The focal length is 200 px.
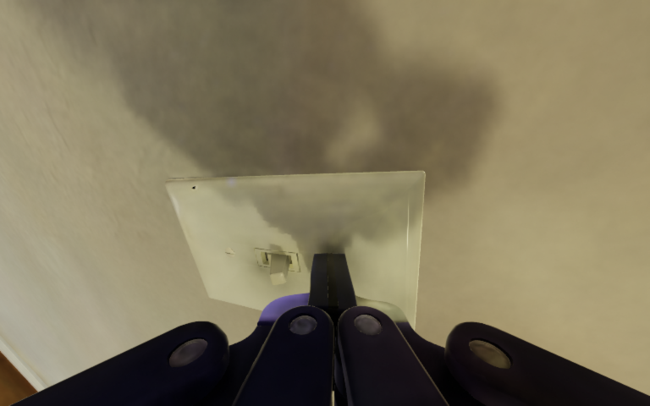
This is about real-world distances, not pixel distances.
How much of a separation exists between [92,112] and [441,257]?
0.621 ft

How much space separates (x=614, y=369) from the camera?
0.068 m

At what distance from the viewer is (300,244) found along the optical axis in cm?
8.7

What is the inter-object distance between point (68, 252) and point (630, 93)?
1.198 feet

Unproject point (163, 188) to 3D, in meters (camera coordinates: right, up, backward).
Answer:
(-0.092, 0.008, -0.111)

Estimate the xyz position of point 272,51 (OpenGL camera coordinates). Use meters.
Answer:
(-0.018, 0.052, -0.067)

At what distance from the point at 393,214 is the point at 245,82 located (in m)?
0.073

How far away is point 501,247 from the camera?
0.215 feet

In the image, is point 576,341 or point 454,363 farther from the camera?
point 576,341

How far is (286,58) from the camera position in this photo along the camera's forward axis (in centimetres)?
6.6

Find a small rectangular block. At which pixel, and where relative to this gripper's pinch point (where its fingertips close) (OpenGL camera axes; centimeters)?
[283, 263], offset (-2.0, 0.5, -0.4)

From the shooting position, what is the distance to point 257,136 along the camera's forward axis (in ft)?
0.264

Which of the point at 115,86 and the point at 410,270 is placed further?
the point at 115,86

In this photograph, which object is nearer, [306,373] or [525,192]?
[306,373]

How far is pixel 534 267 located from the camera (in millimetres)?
65

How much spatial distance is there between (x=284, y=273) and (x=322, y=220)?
0.029 m

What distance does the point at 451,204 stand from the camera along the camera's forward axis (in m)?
0.066

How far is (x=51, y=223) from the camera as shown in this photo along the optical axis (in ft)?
0.596
